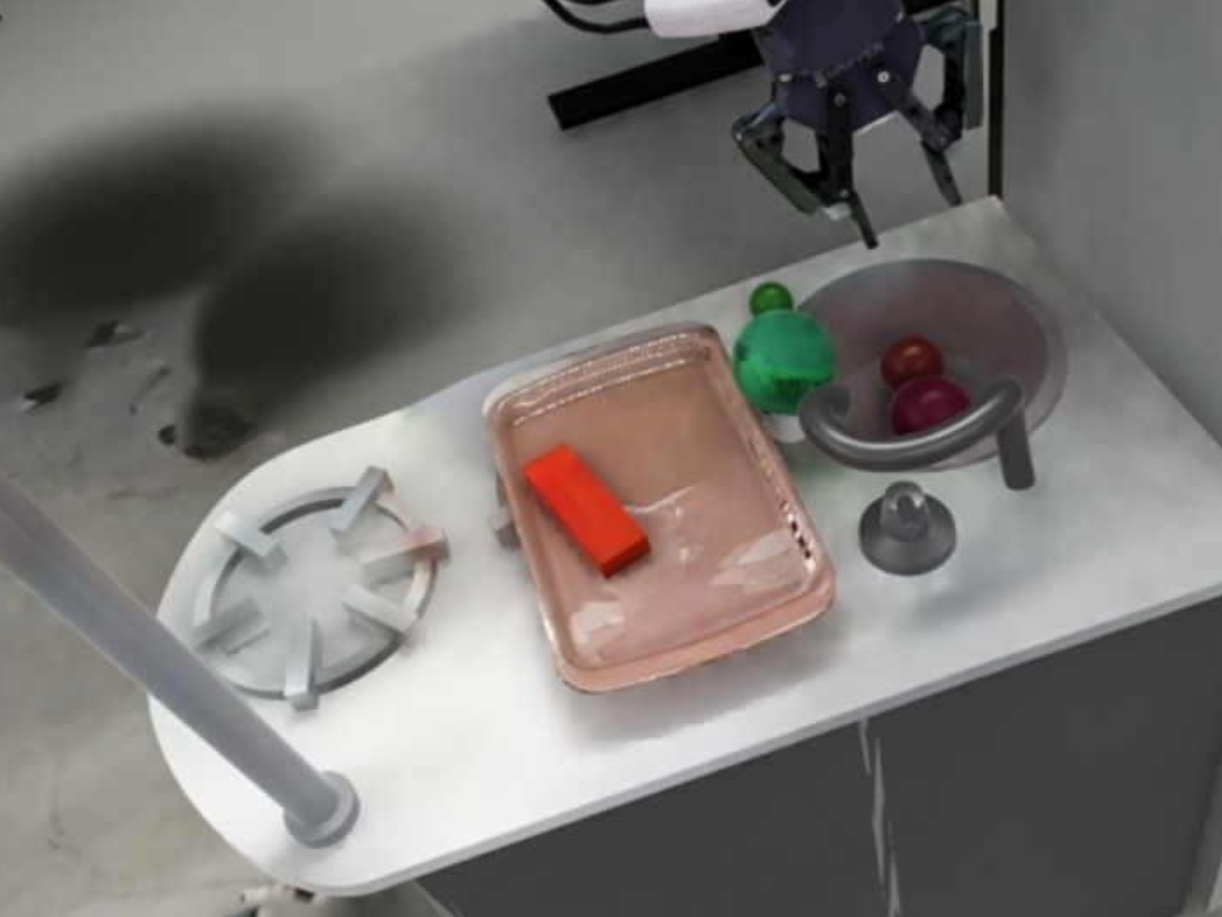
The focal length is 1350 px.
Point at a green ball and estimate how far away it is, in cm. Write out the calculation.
Position in the image: (781, 363)
Endpoints: (745, 397), (819, 323)
Span in pixels = √((819 - 745)² + (397 - 323)²) = 105 px
Real span ≈ 5.7 cm
Depth = focal length · real span / span in pixels = 1350 · 5.7 / 105 = 73.3 cm
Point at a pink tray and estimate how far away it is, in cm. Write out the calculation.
Position in the image: (682, 452)
Endpoints: (523, 546), (782, 460)
Span in pixels = √((782 - 523)² + (546 - 460)²) = 273 px
Real span ≈ 14.6 cm
Depth = focal length · real span / span in pixels = 1350 · 14.6 / 273 = 72.2 cm
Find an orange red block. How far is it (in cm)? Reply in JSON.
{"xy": [621, 548], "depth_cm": 70.0}
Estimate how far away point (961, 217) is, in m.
0.884
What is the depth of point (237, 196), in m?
1.924
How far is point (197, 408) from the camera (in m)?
1.624
